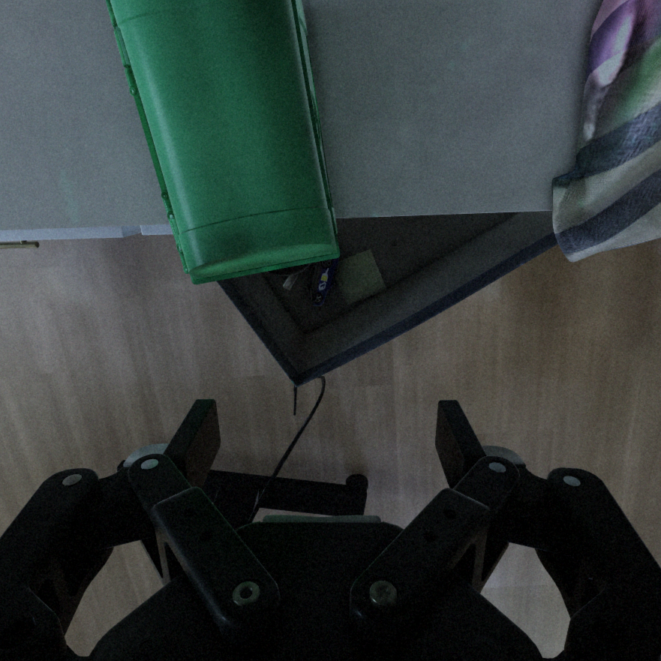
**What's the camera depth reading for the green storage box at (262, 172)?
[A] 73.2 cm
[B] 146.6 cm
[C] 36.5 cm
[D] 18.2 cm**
D

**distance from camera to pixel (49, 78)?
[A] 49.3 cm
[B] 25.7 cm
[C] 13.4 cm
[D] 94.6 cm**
B

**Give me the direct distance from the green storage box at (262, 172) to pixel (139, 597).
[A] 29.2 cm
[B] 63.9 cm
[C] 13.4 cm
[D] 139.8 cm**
D

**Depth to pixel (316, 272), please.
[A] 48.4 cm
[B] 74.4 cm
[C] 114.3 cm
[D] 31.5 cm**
A

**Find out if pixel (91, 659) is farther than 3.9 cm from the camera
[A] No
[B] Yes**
B

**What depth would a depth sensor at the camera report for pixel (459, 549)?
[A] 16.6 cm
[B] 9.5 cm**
B

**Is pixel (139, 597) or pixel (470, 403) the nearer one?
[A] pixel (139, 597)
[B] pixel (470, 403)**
B

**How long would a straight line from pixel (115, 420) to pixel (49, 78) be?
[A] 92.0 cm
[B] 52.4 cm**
A

